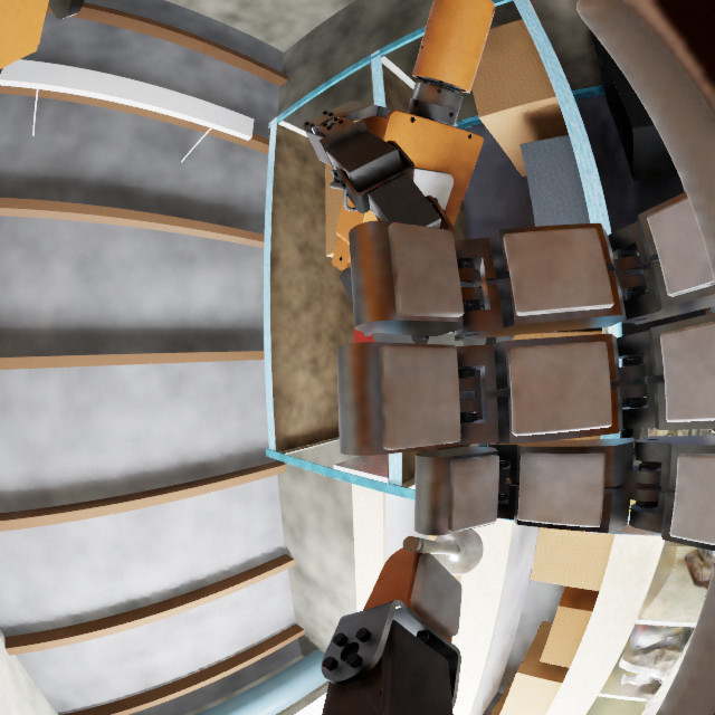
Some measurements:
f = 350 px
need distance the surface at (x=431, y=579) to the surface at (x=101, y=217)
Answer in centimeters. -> 184.1
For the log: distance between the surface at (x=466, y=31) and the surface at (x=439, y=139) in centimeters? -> 9.8
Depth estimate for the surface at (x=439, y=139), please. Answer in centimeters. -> 24.6
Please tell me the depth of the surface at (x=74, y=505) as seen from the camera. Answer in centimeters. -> 116.3
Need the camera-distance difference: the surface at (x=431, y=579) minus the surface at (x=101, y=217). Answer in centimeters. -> -115.9
